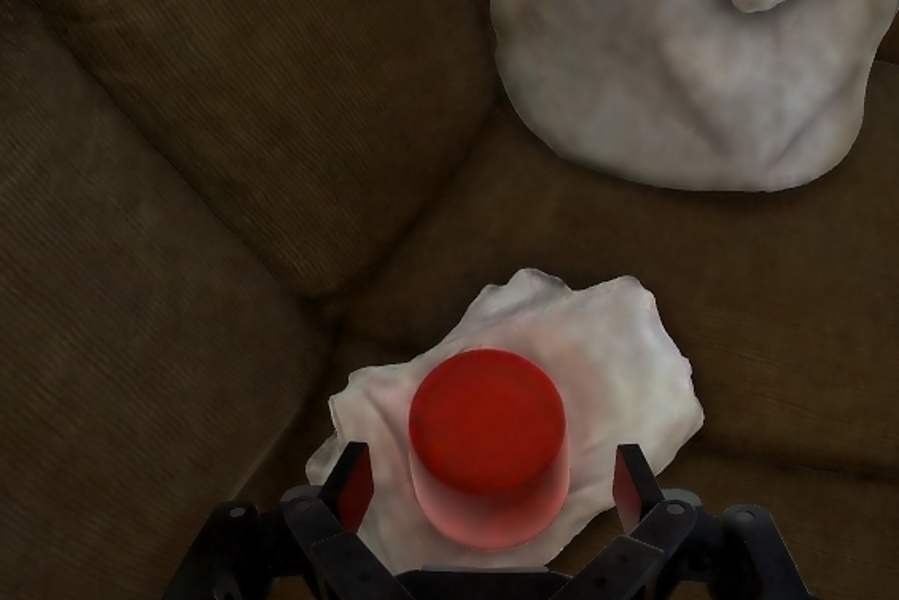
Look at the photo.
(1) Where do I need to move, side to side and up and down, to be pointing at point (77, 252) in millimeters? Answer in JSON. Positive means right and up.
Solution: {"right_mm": -191, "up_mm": 80}
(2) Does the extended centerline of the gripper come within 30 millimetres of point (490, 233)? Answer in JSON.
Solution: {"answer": false}
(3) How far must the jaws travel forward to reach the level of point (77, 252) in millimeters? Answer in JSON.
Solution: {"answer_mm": 8}
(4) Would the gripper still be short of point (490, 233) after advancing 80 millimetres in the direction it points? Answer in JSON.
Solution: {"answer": true}
